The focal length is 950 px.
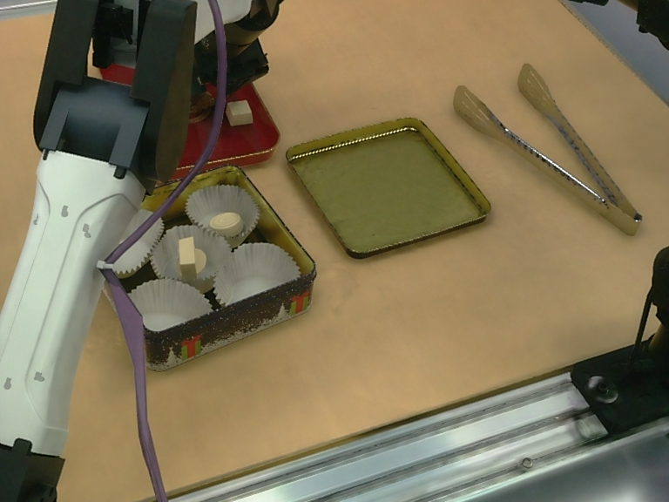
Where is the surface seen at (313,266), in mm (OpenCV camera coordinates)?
(-20, 14, 887)

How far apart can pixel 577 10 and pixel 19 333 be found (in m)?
1.048

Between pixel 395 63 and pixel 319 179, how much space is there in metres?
0.248

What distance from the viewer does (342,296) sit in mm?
927

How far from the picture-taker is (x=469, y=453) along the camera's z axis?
2.724ft

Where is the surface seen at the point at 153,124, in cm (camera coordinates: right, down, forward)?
(-12.2, -8.5, 63.8)

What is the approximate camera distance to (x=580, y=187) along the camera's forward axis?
103.8 centimetres

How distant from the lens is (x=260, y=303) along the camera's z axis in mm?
853

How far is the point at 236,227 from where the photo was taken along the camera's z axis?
0.957m

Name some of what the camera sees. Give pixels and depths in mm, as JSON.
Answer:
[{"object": "white paper cup", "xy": [219, 204], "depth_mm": 981}, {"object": "gold tin lid", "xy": [375, 185], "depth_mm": 1041}, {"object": "white chocolate block", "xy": [187, 247], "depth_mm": 897}, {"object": "white chocolate cube", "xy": [240, 110], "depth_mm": 1081}]

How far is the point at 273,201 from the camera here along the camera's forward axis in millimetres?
1010

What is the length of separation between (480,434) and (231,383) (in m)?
0.225

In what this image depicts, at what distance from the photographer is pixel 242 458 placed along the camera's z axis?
0.794 m

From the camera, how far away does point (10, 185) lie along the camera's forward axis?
99.2 centimetres

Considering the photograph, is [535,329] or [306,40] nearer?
[535,329]

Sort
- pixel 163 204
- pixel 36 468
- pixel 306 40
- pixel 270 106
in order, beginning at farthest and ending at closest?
pixel 306 40 > pixel 270 106 > pixel 163 204 > pixel 36 468

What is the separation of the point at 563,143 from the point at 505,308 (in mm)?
282
